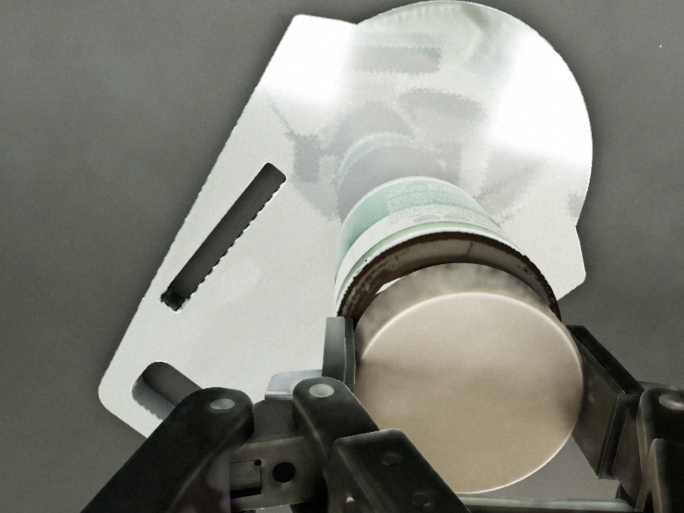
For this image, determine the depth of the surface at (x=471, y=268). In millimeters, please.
approximately 148 mm
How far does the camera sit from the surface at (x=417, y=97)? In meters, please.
approximately 0.278 m
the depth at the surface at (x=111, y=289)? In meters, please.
approximately 0.327 m
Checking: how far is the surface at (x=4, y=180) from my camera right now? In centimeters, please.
approximately 30.9 cm
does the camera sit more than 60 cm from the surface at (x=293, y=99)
no
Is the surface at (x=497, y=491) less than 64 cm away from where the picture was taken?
yes
